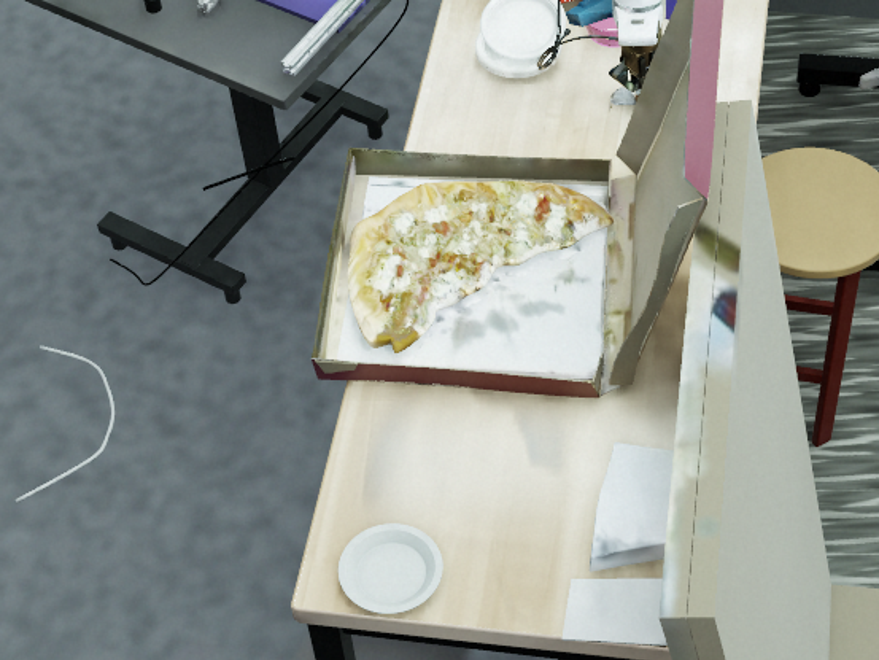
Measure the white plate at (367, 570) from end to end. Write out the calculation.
True span ~ 15.3 cm
Edges: (338, 568), (443, 568)
Span in the image = 443 - 338 = 105 px
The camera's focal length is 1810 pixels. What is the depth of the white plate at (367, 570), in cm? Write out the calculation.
Depth = focal length * true span / span in the image = 1810 * 15.3 / 105 = 263.7 cm
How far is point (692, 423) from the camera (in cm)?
232.1
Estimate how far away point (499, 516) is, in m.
2.702
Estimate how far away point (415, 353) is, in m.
2.868
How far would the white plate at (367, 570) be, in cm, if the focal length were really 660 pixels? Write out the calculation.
Depth = focal length * true span / span in the image = 660 * 15.3 / 105 = 96.2 cm
